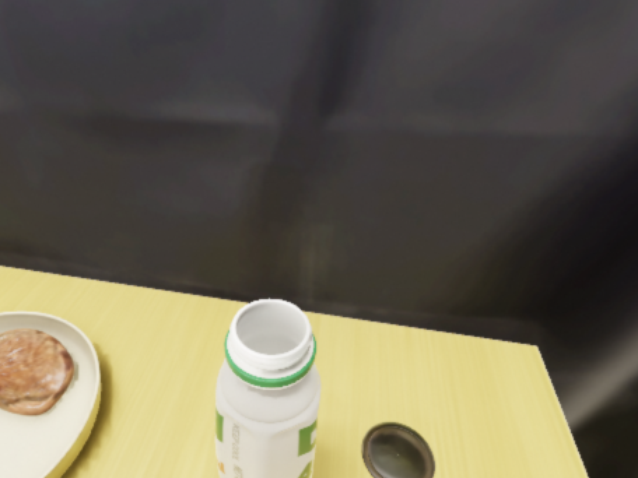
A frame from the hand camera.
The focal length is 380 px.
Input: Please give distance of the white green drink bottle @ (266, 421) from pixel (9, 372). Tell me briefly.
Output: Roughly 299 millimeters.
Input: the white green drink bottle @ (266, 421) further than 250 millimeters from cam
(yes/no)
Output: no
Input: Need depth of pixel (21, 438) from the camera. Tell me briefly.
Output: Roughly 266 millimeters.
Input: Identify the one closer to the camera: pixel (388, 435) or pixel (302, 406). Tell me briefly.
Output: Should be pixel (302, 406).
Input: Taking depth into account, what's the distance between pixel (234, 461) and pixel (388, 435)? Tell me briefly.
Output: Roughly 177 millimeters in a straight line.
Input: Could you check which is nearer to the camera, pixel (246, 373) or pixel (9, 372)? Tell me briefly.
Output: Pixel (246, 373), by the look of it.
